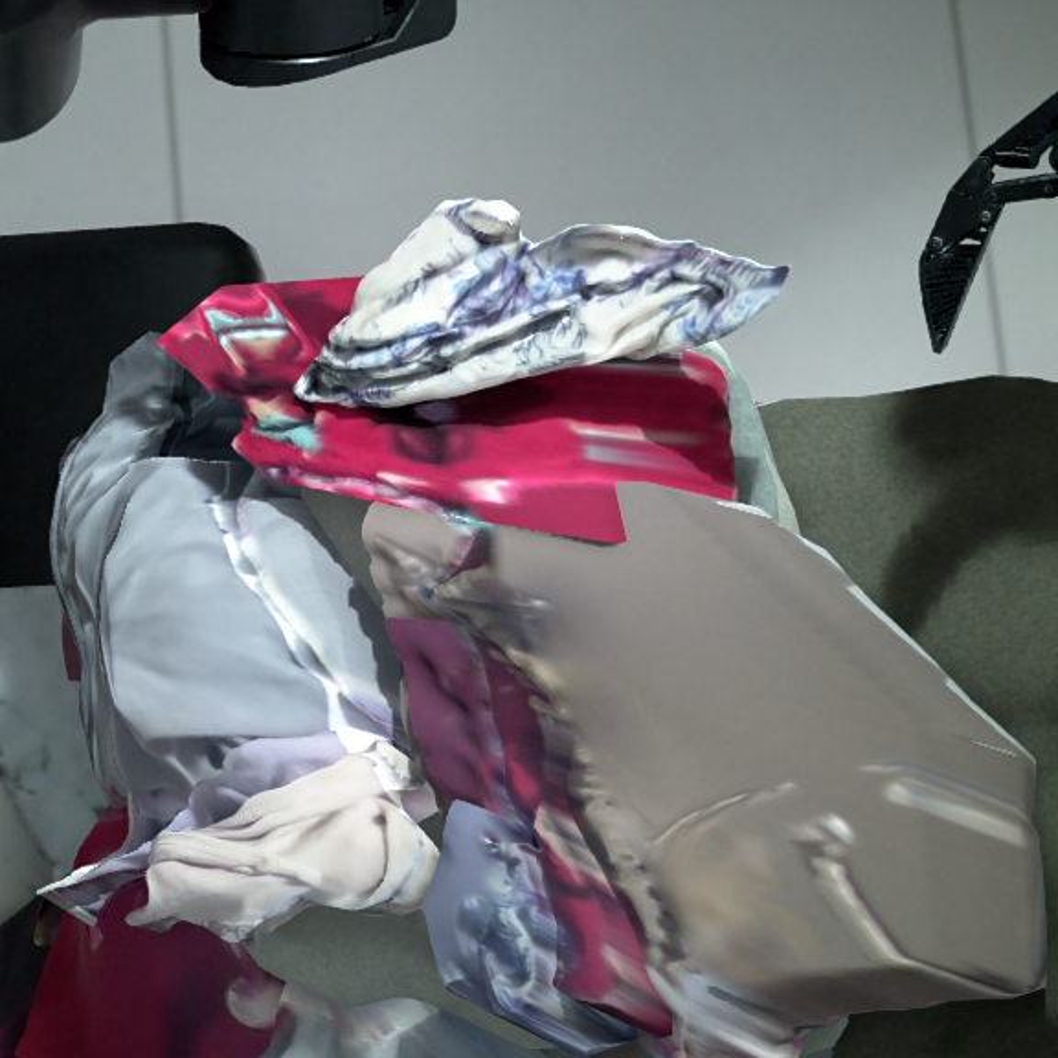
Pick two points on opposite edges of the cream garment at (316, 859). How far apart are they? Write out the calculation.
Real size ≈ 12.9 cm
Opposite edges: (152, 931), (409, 819)
Size in pixels = √((409 - 152)² + (931 - 819)²) = 280 px
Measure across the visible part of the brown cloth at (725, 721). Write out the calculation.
Real size ≈ 27.1 cm
Opposite edges: (615, 484), (860, 1011)
Size in pixels = √((860 - 615)² + (1011 - 484)²) = 581 px
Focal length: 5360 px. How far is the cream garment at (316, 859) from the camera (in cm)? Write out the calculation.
Distance from the camera = focal length × real size / size in pixels = 5360 × 12.9 / 280 = 246.9 cm
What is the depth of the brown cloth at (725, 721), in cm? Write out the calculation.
Distance from the camera = focal length × real size / size in pixels = 5360 × 27.1 / 581 = 250.0 cm
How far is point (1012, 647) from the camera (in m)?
2.515
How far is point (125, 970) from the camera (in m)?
2.486
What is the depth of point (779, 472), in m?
2.579
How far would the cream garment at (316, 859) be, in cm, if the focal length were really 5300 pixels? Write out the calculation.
Distance from the camera = focal length × real size / size in pixels = 5300 × 12.9 / 280 = 244.2 cm
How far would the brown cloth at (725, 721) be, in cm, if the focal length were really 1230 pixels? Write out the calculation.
Distance from the camera = focal length × real size / size in pixels = 1230 × 27.1 / 581 = 57.4 cm
